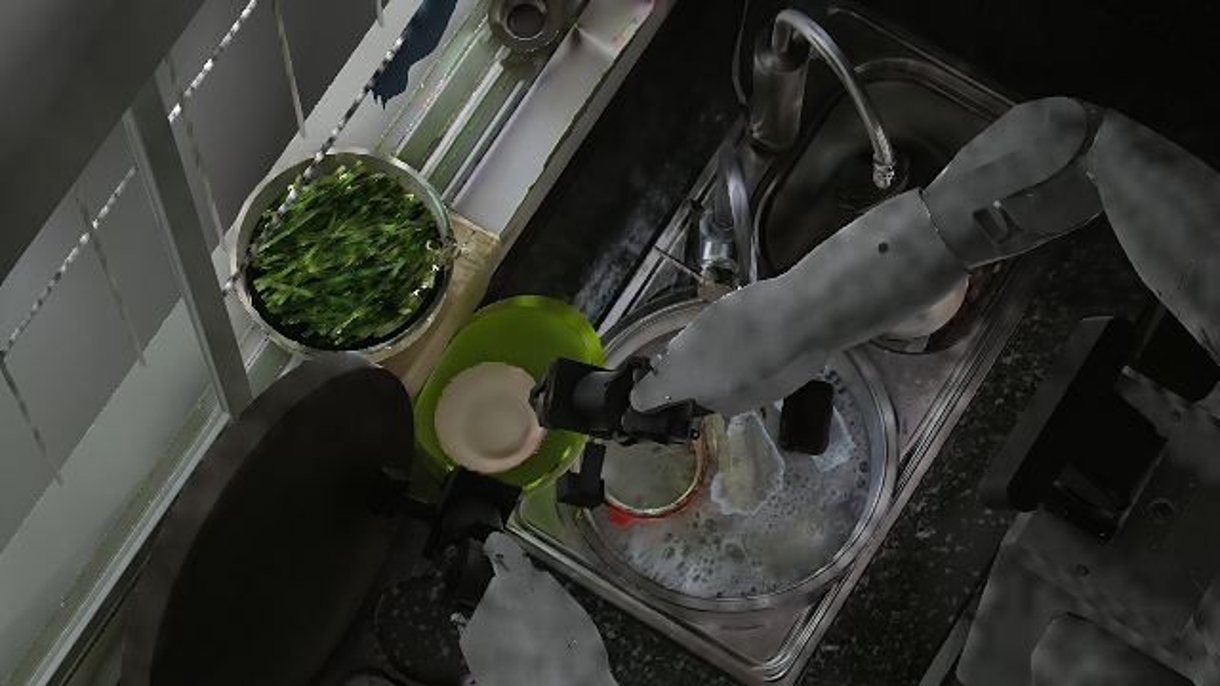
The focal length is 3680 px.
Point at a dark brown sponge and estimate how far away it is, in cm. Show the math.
Location: (813, 431)
Opposite edges: (781, 413), (830, 419)
Apparent span = √((830 − 781)² + (419 − 413)²) = 49 px
Physical span ≈ 5.1 cm
Distance from the camera = focal length × physical span ÷ apparent span = 3680 × 5.1 ÷ 49 = 383.0 cm
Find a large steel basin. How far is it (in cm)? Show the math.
Location: (763, 561)
Opposite edges: (617, 575), (897, 435)
Apparent span = √((897 − 617)² + (575 − 435)²) = 313 px
Physical span ≈ 32.4 cm
Distance from the camera = focal length × physical span ÷ apparent span = 3680 × 32.4 ÷ 313 = 380.9 cm
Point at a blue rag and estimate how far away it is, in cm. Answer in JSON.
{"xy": [397, 69], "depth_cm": 347.5}
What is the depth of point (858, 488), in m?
3.814
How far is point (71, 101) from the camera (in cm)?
239.9
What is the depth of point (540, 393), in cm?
363.6
